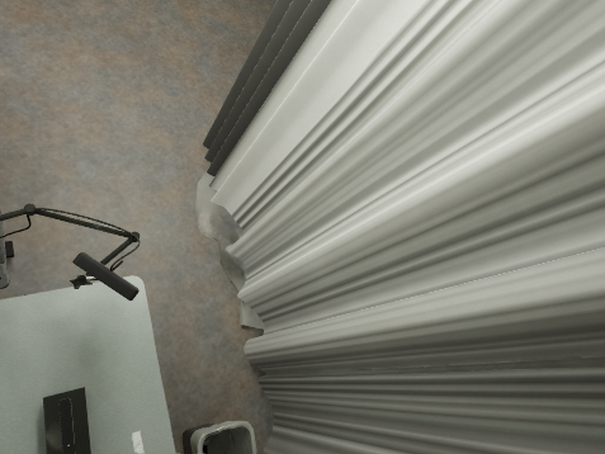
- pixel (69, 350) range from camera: 115.6 centimeters.
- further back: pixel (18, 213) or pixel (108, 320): Pixel (108, 320).
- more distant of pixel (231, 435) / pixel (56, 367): Pixel (231, 435).
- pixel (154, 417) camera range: 121.0 centimeters.
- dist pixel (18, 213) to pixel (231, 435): 130.7 centimeters.
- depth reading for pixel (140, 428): 118.3 centimeters.
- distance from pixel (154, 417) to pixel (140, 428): 4.6 centimeters.
